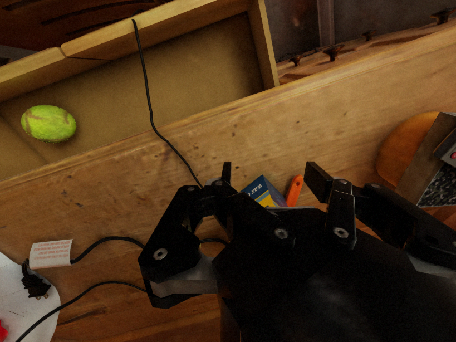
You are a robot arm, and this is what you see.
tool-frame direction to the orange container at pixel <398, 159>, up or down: Down.
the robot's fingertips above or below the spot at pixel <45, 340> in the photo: Above.
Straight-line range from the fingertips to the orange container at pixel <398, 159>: 19.3 cm.
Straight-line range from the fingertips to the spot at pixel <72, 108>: 37.4 cm.
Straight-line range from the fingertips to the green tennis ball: 34.5 cm.
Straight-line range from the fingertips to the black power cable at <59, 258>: 35.6 cm.
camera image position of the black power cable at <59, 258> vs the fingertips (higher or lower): Lower.
